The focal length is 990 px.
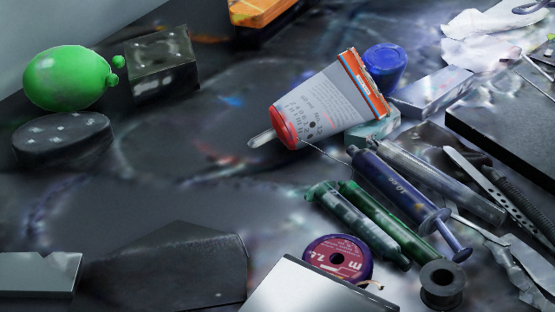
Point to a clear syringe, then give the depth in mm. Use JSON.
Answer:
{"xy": [392, 155], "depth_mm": 741}

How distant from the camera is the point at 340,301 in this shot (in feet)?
2.010

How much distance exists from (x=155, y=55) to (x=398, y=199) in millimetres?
245

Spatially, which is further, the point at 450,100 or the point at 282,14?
the point at 282,14

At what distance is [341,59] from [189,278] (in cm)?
20.9

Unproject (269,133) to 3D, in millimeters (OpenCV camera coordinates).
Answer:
(-6, -17, 760)

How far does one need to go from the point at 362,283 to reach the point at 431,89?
0.205m

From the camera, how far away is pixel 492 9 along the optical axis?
2.895 ft

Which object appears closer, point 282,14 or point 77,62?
point 77,62

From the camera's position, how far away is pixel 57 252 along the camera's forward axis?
708 mm

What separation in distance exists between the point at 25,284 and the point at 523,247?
34.8cm

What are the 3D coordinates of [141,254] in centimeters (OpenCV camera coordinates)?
(-9.7, 7.0, 70.7)

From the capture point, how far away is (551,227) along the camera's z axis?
2.259 ft

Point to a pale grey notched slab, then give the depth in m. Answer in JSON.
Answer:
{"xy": [54, 276], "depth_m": 0.693}

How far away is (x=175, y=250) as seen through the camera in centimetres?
70.8

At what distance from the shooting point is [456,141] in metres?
0.764

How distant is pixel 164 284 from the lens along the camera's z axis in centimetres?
68.7

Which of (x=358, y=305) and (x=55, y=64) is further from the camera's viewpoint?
(x=55, y=64)

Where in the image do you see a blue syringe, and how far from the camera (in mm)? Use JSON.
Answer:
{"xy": [414, 198], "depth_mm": 705}

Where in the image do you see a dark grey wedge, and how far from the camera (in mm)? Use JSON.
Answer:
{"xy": [188, 271], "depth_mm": 694}

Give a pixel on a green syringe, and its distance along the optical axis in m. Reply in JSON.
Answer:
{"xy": [371, 238], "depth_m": 0.690}

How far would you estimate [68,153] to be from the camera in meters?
0.774
